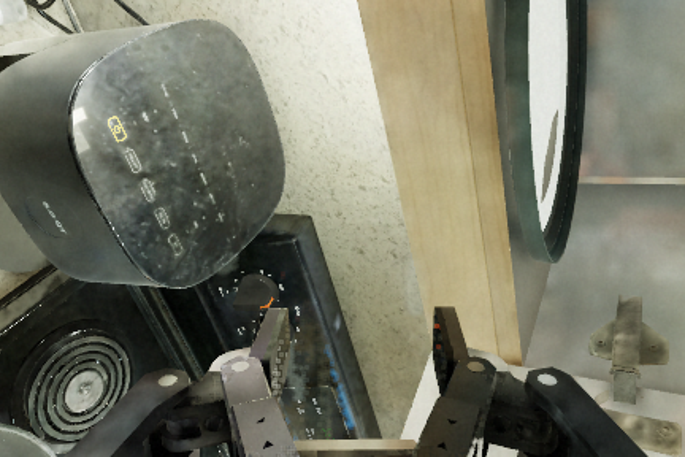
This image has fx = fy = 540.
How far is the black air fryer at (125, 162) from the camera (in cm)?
53.8
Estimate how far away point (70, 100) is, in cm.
45.4
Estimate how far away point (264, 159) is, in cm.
66.2
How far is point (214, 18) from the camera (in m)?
0.66
